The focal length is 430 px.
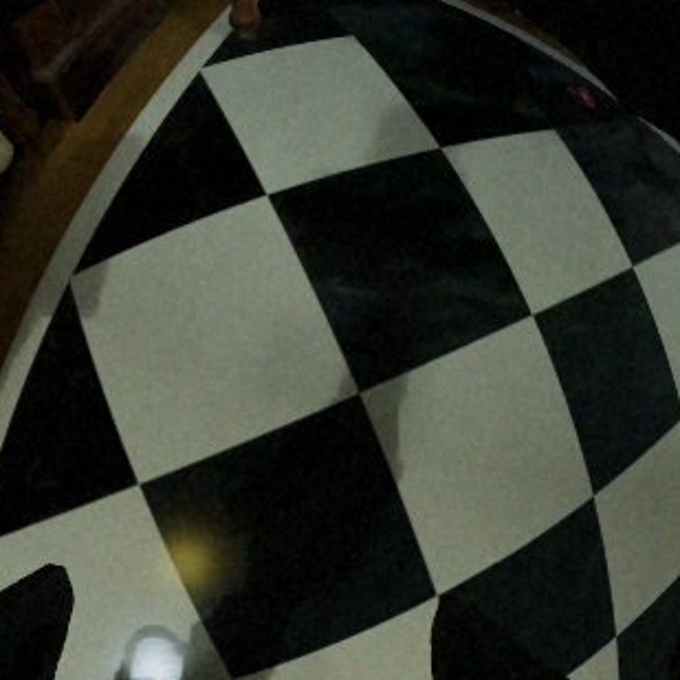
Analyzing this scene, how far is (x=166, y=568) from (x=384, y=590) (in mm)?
216

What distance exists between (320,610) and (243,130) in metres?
0.52

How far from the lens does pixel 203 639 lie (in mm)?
328

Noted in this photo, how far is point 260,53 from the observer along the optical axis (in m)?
0.49

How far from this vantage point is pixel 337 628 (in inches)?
13.97

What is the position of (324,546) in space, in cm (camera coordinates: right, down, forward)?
(-1.0, 19.4, 37.1)

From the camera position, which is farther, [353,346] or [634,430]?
[634,430]

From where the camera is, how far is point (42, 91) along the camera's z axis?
0.36m

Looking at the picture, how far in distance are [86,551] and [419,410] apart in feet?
1.18

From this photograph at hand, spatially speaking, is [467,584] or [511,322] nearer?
[467,584]

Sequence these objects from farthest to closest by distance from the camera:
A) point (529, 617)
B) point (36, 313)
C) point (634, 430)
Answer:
point (634, 430) > point (529, 617) > point (36, 313)

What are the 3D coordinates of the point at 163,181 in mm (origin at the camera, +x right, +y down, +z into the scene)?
(-186, -180, 421)

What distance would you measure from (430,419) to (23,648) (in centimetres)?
39.2

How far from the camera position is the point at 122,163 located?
41.8 centimetres

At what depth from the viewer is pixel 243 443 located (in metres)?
0.38

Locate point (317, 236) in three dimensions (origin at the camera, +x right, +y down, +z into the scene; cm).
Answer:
(-2.1, -10.7, 43.6)

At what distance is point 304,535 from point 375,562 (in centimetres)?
7.6

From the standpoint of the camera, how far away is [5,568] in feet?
0.98

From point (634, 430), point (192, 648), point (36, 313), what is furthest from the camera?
point (634, 430)

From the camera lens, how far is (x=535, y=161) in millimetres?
522

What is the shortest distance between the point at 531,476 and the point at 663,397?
10.59 inches

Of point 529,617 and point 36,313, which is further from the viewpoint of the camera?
point 529,617

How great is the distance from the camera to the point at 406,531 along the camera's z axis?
1.272 ft
